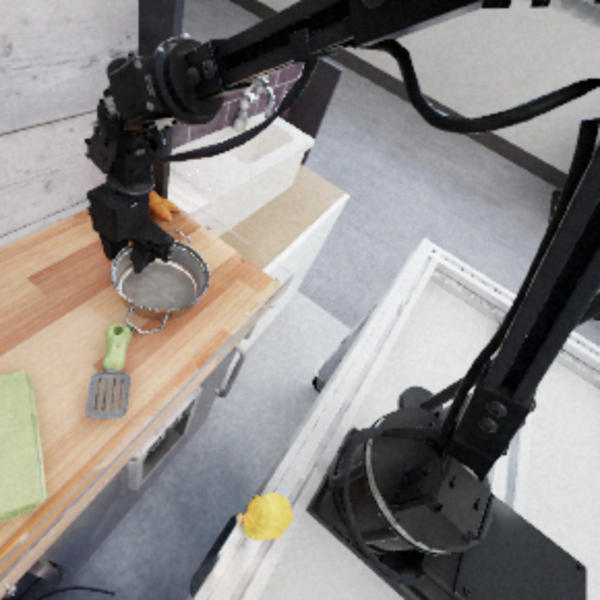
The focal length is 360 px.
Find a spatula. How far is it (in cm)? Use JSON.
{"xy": [116, 363], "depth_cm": 32.8}
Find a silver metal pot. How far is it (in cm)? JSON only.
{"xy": [185, 274], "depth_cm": 43.1}
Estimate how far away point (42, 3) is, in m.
0.281
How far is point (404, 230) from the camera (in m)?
1.665
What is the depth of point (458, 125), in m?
0.130
